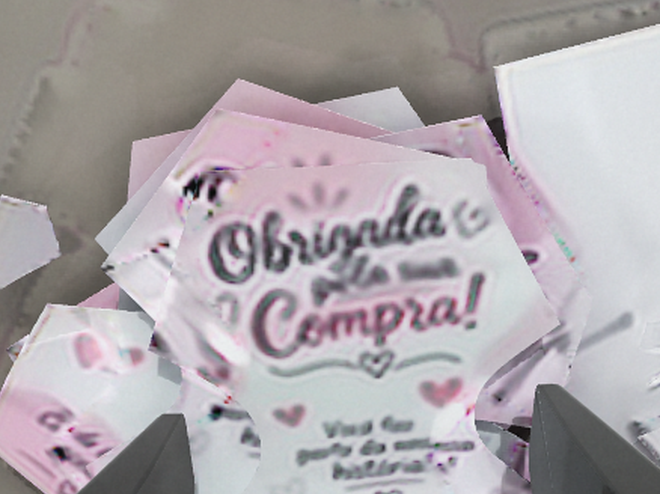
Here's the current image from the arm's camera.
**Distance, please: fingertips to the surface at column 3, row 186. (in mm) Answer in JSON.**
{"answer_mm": 57}

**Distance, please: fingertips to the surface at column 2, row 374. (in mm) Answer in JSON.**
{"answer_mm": 55}

